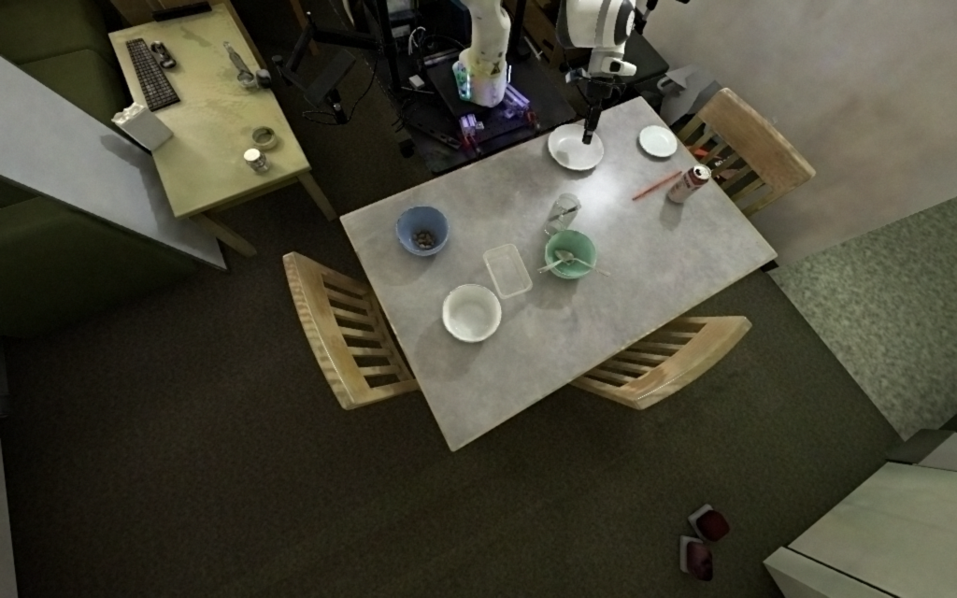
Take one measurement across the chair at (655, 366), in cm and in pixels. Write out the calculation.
True size ≈ 42.7 cm
Edges: (605, 397), (740, 315)
Apparent size = √((740 - 605)² + (397 - 315)²) = 158 px
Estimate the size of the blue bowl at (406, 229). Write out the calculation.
True size ≈ 15.2 cm
Edges: (399, 218), (445, 241)
Apparent size = √((445 - 399)² + (241 - 218)²) = 51 px
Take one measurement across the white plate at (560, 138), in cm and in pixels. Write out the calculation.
True size ≈ 19.6 cm
Edges: (547, 147), (602, 147)
Apparent size = 602 - 547 = 55 px
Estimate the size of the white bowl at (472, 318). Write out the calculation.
True size ≈ 15.8 cm
Edges: (441, 313), (500, 313)
Apparent size = 500 - 441 = 59 px
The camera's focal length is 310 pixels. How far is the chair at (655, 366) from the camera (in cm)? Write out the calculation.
Distance = focal length × true size / apparent size = 310 × 42.7 / 158 = 83.8 cm
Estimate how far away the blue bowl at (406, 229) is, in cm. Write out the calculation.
Distance = focal length × true size / apparent size = 310 × 15.2 / 51 = 92.4 cm
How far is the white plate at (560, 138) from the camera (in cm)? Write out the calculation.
Distance = focal length × true size / apparent size = 310 × 19.6 / 55 = 110.5 cm
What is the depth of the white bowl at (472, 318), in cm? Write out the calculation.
Distance = focal length × true size / apparent size = 310 × 15.8 / 59 = 83.0 cm
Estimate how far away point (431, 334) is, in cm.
87.5
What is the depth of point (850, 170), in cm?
137.4
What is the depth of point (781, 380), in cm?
168.4
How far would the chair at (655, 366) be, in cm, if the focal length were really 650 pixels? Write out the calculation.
Distance = focal length × true size / apparent size = 650 × 42.7 / 158 = 175.7 cm
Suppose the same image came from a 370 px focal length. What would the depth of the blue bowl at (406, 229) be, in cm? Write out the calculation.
Distance = focal length × true size / apparent size = 370 × 15.2 / 51 = 110.3 cm
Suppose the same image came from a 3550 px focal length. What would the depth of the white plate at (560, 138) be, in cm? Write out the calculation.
Distance = focal length × true size / apparent size = 3550 × 19.6 / 55 = 1265.1 cm
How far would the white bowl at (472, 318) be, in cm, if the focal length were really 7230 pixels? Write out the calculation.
Distance = focal length × true size / apparent size = 7230 × 15.8 / 59 = 1936.2 cm
